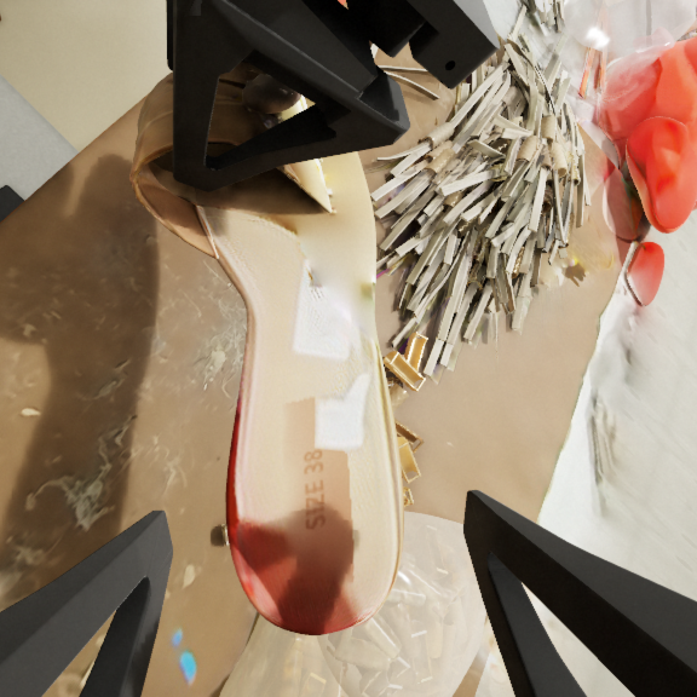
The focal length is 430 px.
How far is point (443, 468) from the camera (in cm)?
36.3
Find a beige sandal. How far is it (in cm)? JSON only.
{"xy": [328, 577], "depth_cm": 12.9}
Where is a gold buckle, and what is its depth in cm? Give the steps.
Location: (402, 369)
Opposite edges: (387, 354), (421, 386)
Span in the image = sqrt((421 - 387)**2 + (386 - 354)**2) = 47 px
True span ~ 3.6 cm
Depth = focal length * true span / span in the image = 430 * 3.6 / 47 = 32.9 cm
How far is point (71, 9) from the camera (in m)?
0.977
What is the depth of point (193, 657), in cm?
26.6
